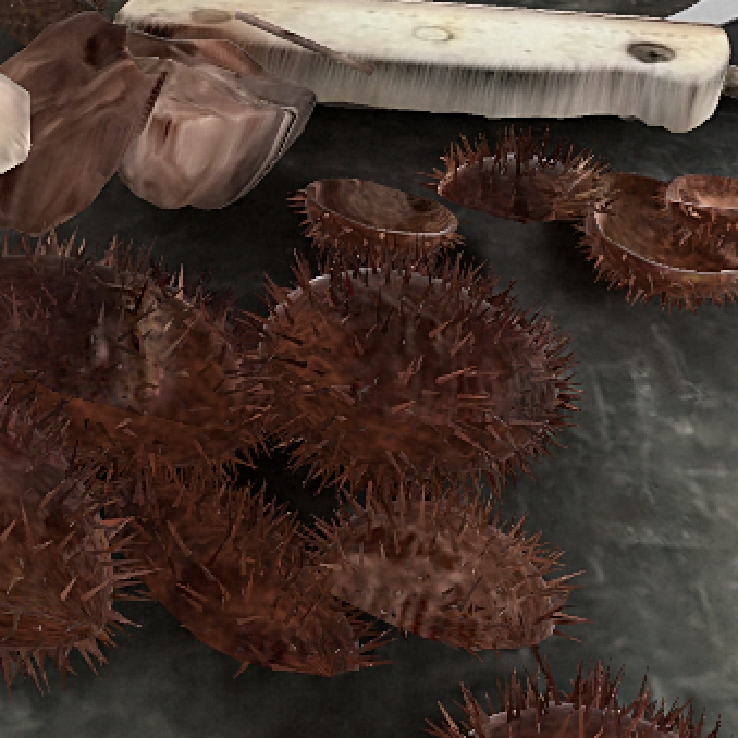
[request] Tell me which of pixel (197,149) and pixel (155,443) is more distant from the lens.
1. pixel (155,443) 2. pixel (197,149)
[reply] 2. pixel (197,149)
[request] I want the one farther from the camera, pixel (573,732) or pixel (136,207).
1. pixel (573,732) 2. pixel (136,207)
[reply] 2. pixel (136,207)
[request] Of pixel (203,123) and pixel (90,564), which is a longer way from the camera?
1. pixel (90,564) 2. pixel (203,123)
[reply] 2. pixel (203,123)
